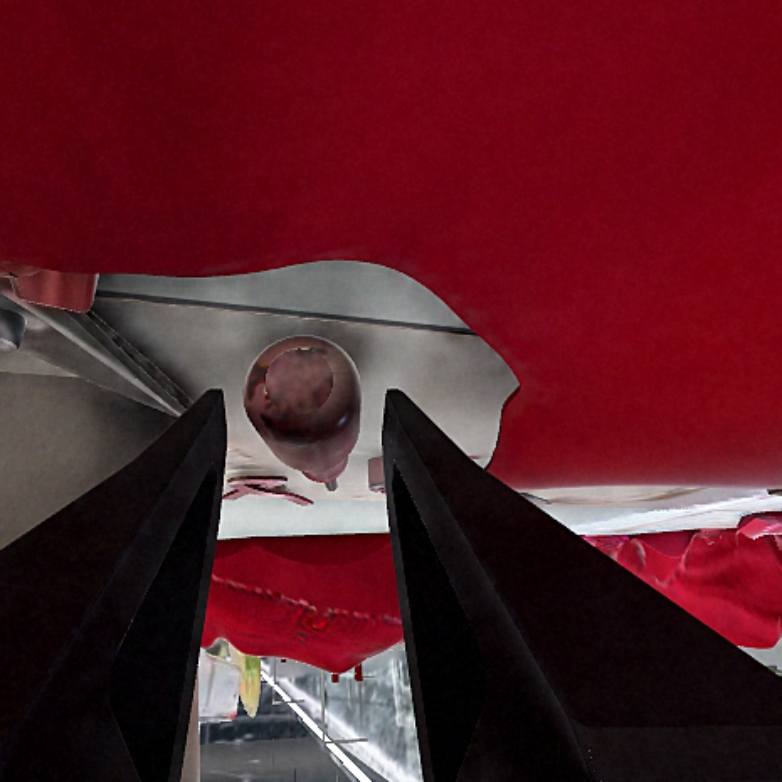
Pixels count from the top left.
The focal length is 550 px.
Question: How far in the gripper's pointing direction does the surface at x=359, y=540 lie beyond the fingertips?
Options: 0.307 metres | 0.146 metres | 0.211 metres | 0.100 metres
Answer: 0.146 metres

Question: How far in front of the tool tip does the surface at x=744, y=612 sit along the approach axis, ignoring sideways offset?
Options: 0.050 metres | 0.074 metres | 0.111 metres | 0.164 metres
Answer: 0.111 metres

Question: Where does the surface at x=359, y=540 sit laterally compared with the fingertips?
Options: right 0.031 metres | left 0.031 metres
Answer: right 0.031 metres

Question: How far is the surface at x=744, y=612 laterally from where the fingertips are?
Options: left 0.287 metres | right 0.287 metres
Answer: right 0.287 metres

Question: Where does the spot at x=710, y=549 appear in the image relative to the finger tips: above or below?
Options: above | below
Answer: below

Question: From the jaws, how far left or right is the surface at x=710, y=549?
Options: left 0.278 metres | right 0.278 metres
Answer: right 0.278 metres

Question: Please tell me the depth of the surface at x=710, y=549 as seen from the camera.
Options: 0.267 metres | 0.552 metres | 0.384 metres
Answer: 0.384 metres

